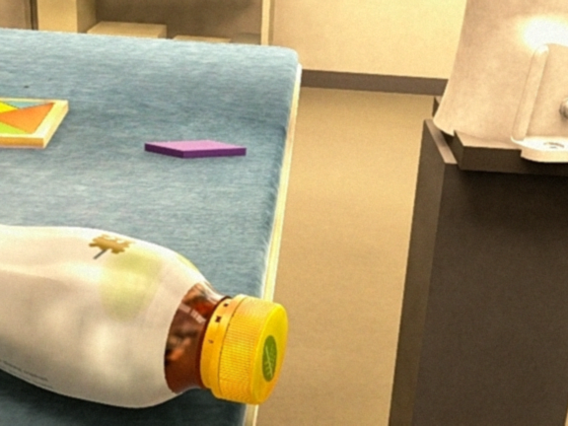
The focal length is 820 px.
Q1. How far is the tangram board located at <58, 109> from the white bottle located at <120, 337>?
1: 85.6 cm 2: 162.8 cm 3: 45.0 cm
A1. 3

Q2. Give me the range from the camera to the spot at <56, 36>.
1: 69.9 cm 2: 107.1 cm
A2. 2

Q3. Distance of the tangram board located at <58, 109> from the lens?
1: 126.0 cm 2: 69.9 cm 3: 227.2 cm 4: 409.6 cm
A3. 2

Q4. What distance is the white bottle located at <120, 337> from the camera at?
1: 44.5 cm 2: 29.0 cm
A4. 2

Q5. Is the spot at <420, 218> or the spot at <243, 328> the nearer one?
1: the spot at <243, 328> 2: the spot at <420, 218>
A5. 1

